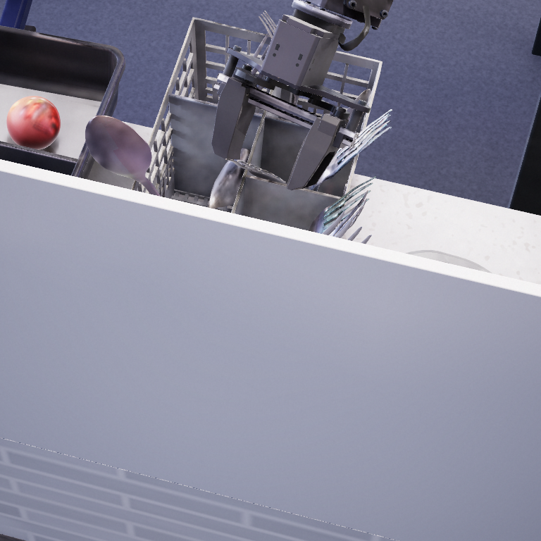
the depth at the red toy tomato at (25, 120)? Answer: 1.037 meters.
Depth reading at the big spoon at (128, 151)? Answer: 0.882 meters.
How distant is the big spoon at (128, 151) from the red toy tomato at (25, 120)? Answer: 0.185 meters.
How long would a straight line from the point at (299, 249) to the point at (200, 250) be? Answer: 0.037 meters.
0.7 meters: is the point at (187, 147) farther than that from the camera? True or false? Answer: True.
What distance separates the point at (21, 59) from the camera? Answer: 1.098 meters.
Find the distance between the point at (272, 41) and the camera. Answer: 0.845 meters.
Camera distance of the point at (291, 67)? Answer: 0.842 meters.
